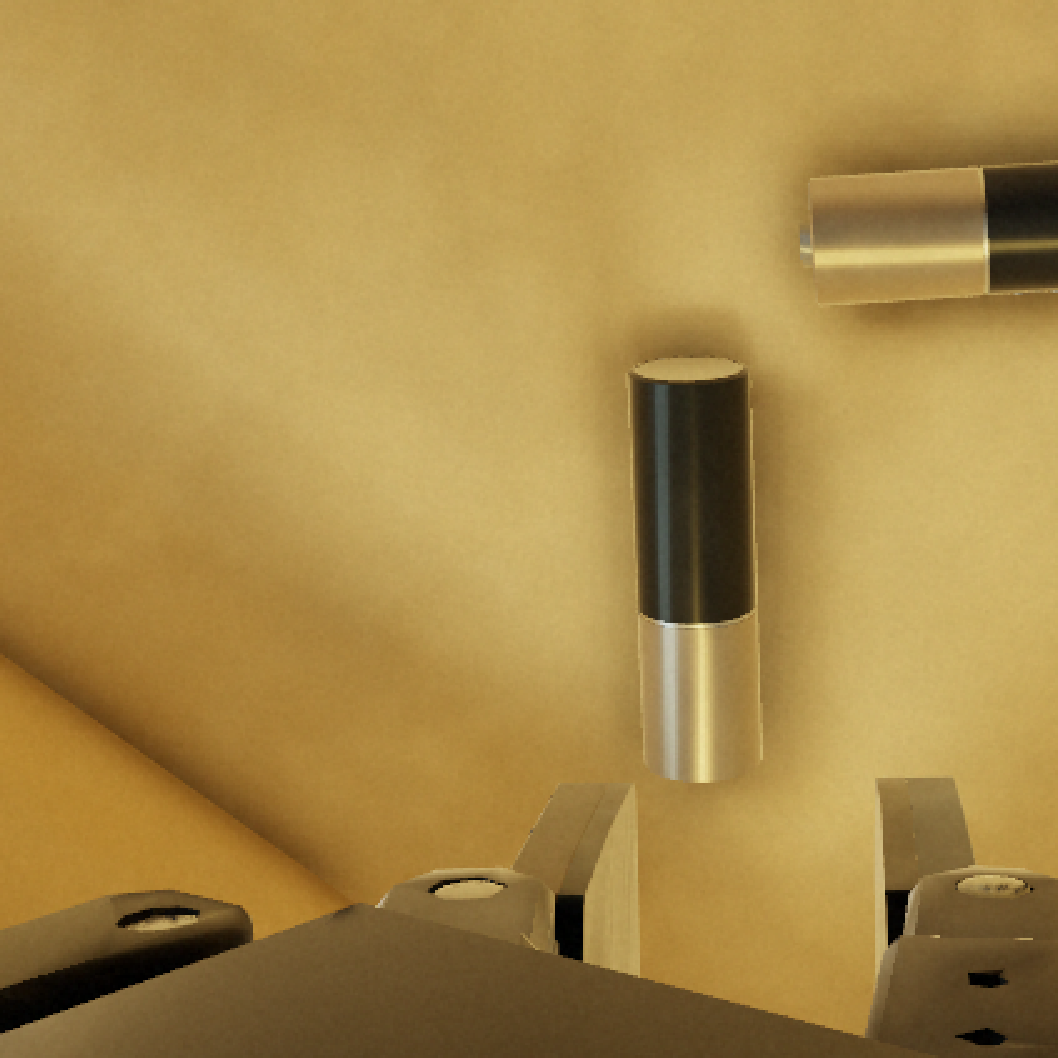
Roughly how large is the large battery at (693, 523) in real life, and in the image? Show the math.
Actual size: about 5.0 cm
Edges: (688, 357), (701, 782)
Size in the image = sqrt((701 - 688)^2 + (782 - 357)^2) = 425 px
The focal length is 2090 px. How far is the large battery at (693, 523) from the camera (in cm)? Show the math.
Distance from the camera = focal length * actual size / size in the image = 2090 * 5.0 / 425 = 24.6 cm
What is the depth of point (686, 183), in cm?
24.6
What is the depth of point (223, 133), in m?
0.244
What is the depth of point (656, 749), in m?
0.249
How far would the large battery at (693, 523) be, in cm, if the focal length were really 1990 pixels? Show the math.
Distance from the camera = focal length * actual size / size in the image = 1990 * 5.0 / 425 = 23.4 cm
